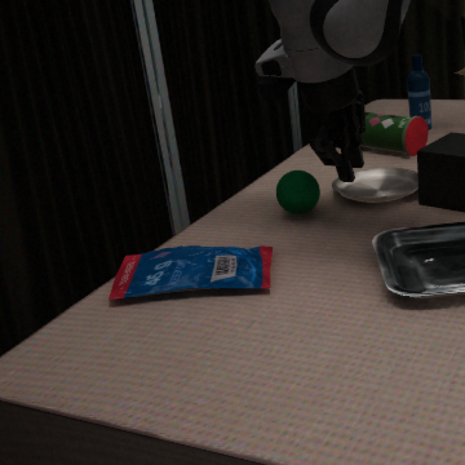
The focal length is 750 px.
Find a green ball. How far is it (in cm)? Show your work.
Location: (295, 200)
Edges: (276, 192), (320, 192)
Apparent size = 320 - 276 = 44 px
Actual size: about 6.2 cm
Distance = focal length * actual size / apparent size = 750 * 6.2 / 44 = 105.7 cm
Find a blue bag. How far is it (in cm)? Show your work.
Location: (134, 268)
Edges: (116, 274), (270, 263)
Apparent size = sqrt((270 - 116)^2 + (274 - 263)^2) = 154 px
Actual size: about 19.2 cm
Distance = focal length * actual size / apparent size = 750 * 19.2 / 154 = 93.5 cm
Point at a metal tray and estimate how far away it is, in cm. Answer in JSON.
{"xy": [435, 256], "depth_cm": 91.8}
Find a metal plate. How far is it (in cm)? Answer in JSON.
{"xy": [376, 191], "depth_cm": 115.7}
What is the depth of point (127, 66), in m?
1.212
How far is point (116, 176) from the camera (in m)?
1.207
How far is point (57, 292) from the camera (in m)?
1.097
